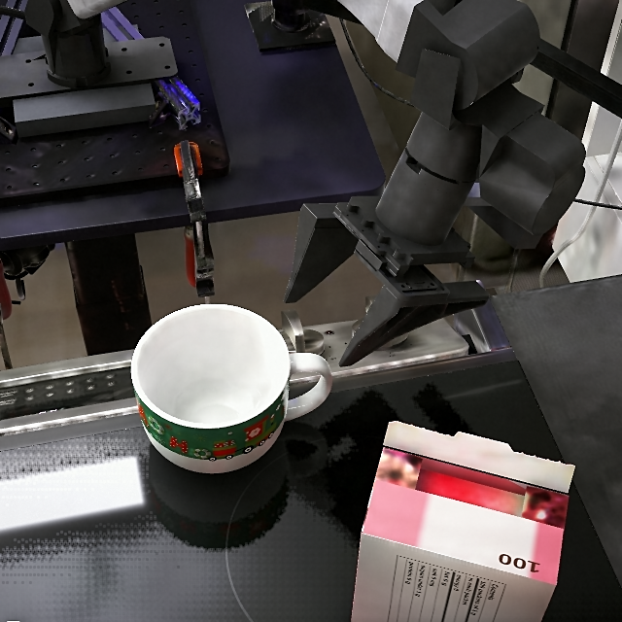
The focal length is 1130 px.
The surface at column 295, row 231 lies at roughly 2.39 meters from the camera.
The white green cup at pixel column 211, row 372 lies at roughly 0.95 meters from the camera.
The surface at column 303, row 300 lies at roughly 2.27 meters from the camera.
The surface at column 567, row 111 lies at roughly 1.91 meters from the camera.
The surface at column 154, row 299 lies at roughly 2.26 meters from the camera.
